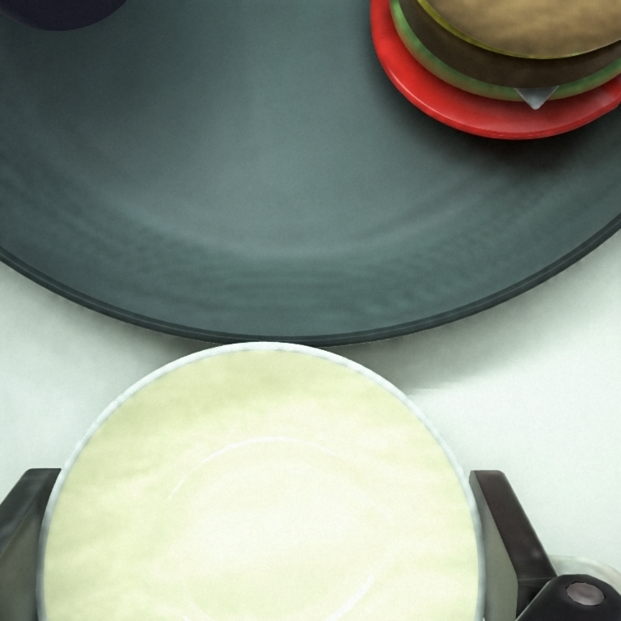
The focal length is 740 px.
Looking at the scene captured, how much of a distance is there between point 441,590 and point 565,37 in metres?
0.118

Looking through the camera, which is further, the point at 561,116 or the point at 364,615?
the point at 561,116

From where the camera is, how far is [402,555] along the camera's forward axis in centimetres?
16.1

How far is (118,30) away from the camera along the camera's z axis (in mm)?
220

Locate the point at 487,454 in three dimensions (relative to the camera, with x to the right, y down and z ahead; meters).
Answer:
(0.050, 0.040, 0.206)

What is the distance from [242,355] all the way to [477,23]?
0.290ft

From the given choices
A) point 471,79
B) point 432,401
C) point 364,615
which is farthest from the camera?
point 432,401

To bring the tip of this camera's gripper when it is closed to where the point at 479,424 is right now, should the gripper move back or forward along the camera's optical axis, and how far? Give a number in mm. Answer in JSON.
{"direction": "forward", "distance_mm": 45}

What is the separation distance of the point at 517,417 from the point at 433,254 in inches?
2.04

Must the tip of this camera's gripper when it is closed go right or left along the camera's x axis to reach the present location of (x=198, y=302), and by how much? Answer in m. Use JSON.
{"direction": "left", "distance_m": 0.021}

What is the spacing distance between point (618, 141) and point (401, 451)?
0.112 m

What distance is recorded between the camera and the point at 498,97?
0.627 ft

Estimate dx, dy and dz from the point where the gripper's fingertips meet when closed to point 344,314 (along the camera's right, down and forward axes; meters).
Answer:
(0.018, -0.037, 0.028)

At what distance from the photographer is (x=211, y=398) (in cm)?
15.9

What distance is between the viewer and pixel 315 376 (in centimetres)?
15.2

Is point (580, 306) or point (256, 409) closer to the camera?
point (256, 409)

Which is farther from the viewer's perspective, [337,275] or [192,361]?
[337,275]

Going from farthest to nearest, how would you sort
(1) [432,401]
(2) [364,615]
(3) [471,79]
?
(1) [432,401]
(3) [471,79]
(2) [364,615]

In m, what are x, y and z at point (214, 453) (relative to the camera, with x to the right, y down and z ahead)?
(-0.022, 0.033, 0.169)

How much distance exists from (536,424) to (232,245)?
9.9 cm

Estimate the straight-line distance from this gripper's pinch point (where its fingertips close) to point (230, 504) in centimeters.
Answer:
1.3

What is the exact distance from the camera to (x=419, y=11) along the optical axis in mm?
175

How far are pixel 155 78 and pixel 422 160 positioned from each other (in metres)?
0.082

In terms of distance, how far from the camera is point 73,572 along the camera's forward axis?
5.68 inches

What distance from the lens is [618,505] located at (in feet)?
0.669

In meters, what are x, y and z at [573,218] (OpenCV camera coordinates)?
(0.069, -0.024, 0.193)

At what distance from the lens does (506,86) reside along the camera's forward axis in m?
0.180
